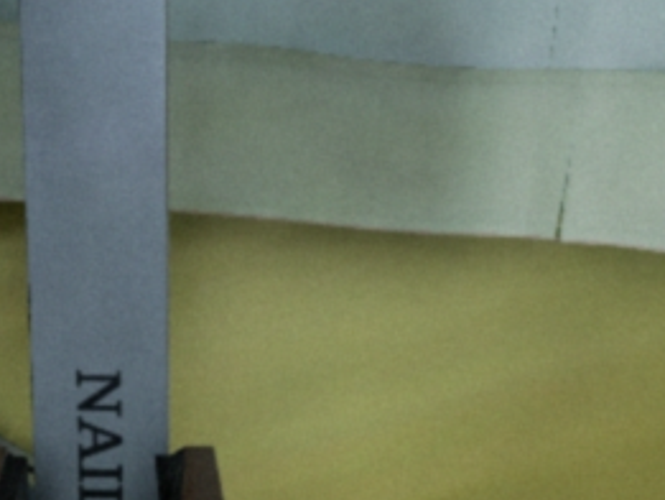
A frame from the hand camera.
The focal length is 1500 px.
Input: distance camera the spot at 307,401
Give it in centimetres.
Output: 30.7 centimetres
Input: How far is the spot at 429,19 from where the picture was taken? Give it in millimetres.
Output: 277 millimetres
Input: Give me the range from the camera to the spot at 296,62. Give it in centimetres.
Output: 27.7 centimetres
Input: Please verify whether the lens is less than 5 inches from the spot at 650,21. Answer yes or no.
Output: no
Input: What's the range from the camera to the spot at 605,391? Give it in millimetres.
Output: 309 millimetres
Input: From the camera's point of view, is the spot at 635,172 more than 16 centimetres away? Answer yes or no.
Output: yes
